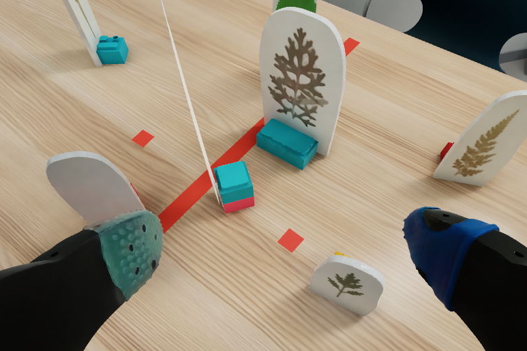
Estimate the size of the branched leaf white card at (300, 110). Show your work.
Real span ≈ 15.2 cm
Opposite edges: (299, 168), (304, 9)
Span in pixels = √((304 − 299)² + (168 − 9)²) = 159 px
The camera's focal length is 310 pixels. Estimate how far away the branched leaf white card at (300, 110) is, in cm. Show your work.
Depth = focal length × real span / span in pixels = 310 × 15.2 / 159 = 29.6 cm
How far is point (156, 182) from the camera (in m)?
0.340
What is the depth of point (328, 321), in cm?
27.2
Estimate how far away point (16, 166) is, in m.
0.346
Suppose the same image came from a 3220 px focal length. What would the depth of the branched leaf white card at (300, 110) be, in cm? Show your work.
Depth = focal length × real span / span in pixels = 3220 × 15.2 / 159 = 307.8 cm
